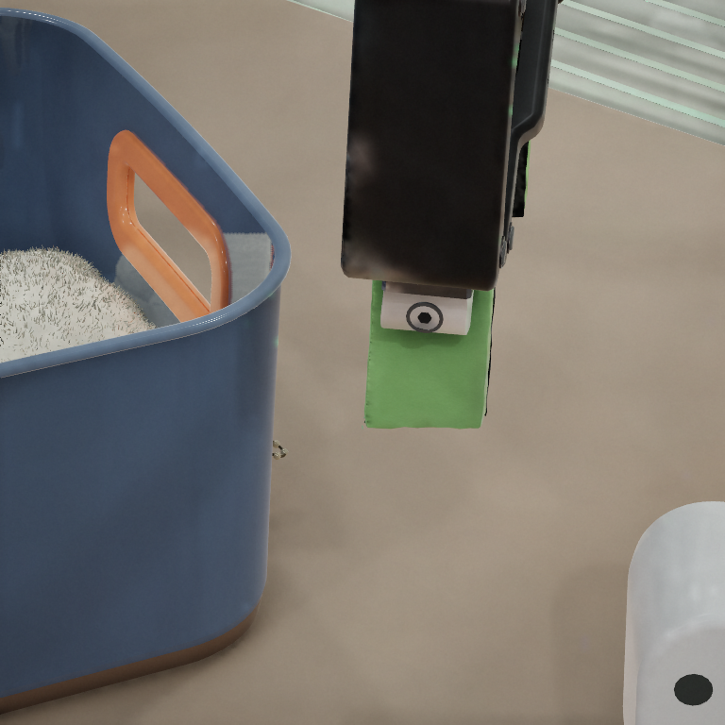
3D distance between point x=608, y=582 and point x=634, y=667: 11.9 centimeters
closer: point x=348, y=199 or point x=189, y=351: Point x=348, y=199
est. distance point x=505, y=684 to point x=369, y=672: 3.3 centimeters
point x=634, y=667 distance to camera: 60.4 centimeters
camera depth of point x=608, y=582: 72.2 centimeters
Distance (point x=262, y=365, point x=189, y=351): 2.7 centimeters
